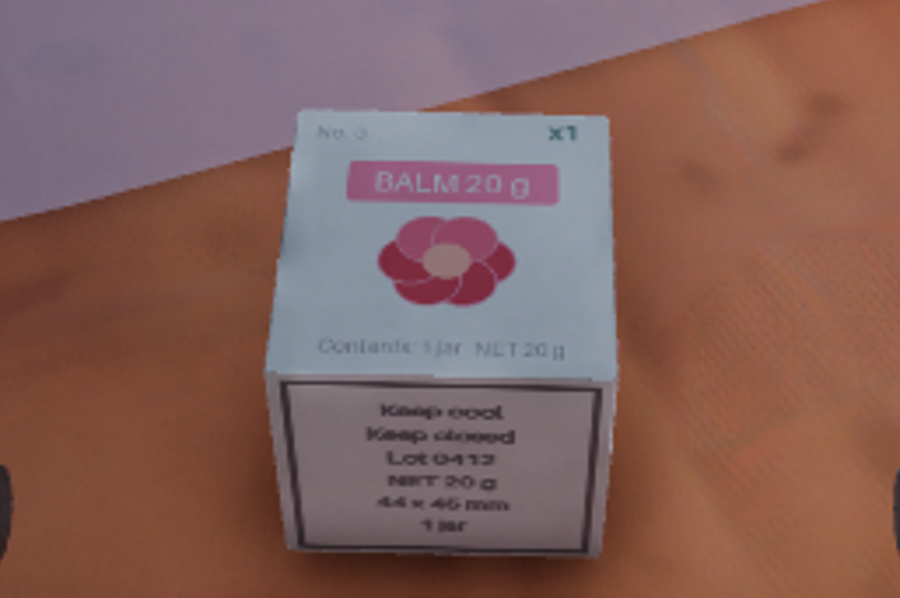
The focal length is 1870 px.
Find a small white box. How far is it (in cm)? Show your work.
Position in the image: (383, 312)
Opposite edges: (436, 552), (445, 112)
Size in the image = √((445 − 436)² + (552 − 112)²) = 440 px
Physical size ≈ 5.9 cm
Depth = focal length × physical size / size in the image = 1870 × 5.9 / 440 = 25.1 cm
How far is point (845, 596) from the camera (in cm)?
25.2
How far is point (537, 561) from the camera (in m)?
0.255
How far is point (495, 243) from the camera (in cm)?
24.1
